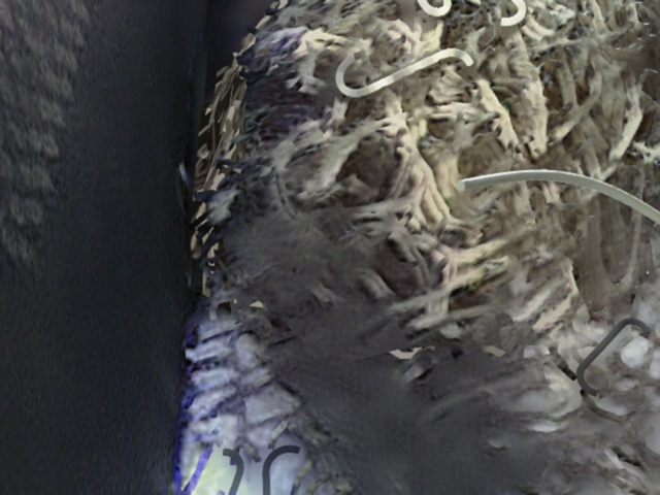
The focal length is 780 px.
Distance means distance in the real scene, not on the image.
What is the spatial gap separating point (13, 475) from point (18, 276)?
0.027 metres

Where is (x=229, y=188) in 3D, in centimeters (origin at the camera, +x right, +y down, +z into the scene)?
(-2.5, -1.5, 19.2)

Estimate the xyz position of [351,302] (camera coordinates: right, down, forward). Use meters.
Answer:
(0.005, 0.013, 0.184)

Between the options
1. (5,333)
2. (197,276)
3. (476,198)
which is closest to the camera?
(5,333)

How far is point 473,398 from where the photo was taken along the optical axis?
182 mm

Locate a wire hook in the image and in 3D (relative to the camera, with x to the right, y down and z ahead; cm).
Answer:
(240, 472), at (-2.0, 4.9, 17.1)

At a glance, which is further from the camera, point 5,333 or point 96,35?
point 96,35

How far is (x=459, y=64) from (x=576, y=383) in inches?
3.09

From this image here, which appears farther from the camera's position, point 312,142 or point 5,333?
point 312,142

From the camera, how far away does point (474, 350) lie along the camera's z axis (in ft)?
0.597

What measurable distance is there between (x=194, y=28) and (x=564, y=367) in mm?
151

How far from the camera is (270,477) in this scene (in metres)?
0.173

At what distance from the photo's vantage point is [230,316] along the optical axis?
199 mm

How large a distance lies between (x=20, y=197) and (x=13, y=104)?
13mm

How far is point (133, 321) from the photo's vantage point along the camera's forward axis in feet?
0.514

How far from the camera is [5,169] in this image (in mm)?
108

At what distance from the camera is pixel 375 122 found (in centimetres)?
17.1

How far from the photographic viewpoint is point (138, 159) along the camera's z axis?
17.2cm
